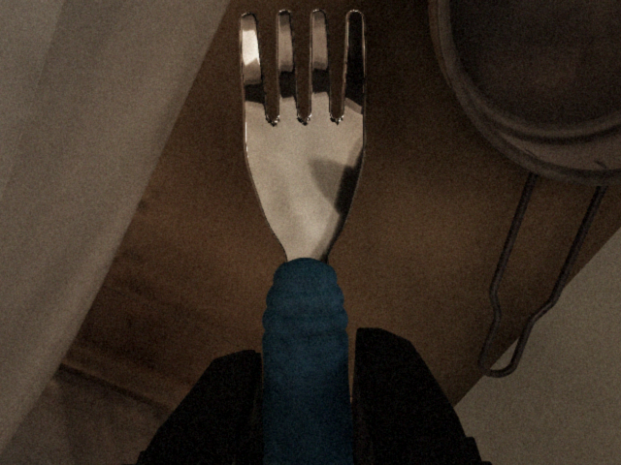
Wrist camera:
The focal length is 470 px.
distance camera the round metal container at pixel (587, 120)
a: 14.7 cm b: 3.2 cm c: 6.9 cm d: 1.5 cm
a
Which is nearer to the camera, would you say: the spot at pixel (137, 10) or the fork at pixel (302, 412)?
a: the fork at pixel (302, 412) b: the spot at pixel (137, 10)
b
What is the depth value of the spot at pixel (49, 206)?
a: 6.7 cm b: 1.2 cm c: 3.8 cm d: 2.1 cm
a
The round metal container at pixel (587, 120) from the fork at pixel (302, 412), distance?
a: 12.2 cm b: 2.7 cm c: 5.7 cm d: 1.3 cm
a
